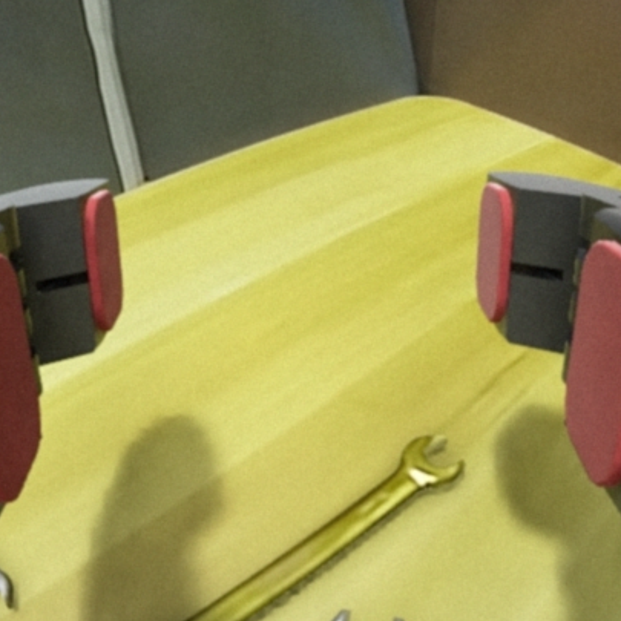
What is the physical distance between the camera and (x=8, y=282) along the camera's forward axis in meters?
0.08

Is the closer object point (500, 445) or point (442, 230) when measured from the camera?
point (500, 445)

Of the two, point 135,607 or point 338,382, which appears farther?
point 338,382

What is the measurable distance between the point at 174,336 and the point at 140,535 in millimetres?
100

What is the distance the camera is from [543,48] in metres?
0.44

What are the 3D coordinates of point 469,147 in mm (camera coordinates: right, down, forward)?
(119, -123, 429)

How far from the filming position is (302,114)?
456mm

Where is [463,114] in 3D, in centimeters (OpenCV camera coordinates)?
(13.2, -17.2, 49.0)

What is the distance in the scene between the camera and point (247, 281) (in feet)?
0.95

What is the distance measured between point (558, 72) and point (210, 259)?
1.111ft

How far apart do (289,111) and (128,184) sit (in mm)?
144

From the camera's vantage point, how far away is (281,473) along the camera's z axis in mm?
201

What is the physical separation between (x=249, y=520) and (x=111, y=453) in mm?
60

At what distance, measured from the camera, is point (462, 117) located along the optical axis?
1.585 feet

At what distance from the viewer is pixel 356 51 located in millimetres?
462

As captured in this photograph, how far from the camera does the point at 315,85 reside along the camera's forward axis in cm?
45.0

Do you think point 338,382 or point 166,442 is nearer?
point 166,442

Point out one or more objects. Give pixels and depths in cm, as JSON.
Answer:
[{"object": "gold ratcheting wrench", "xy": [405, 483], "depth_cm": 19.1}]
